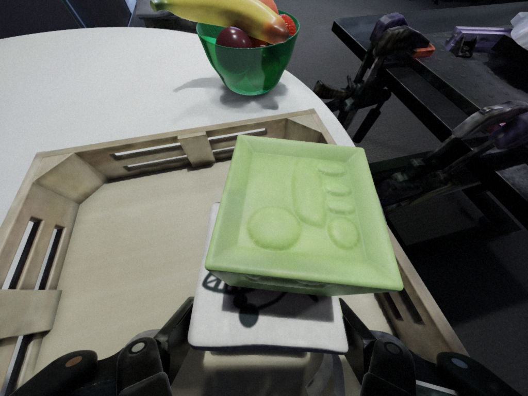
Check whether the spot at pixel (500, 137) sits less than 20 in away from the jaw tips. Answer in JSON. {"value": true}
I want to touch the green bowl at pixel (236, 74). How should I move, in my own frame (inches)? Roughly is fine. Answer in JSON. Count right and up and forward as positive. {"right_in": -2, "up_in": 10, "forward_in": 5}
Which is nearer the gripper: the spot at pixel (182, 175), or the spot at pixel (345, 121)? Answer in JSON. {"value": "spot at pixel (182, 175)"}
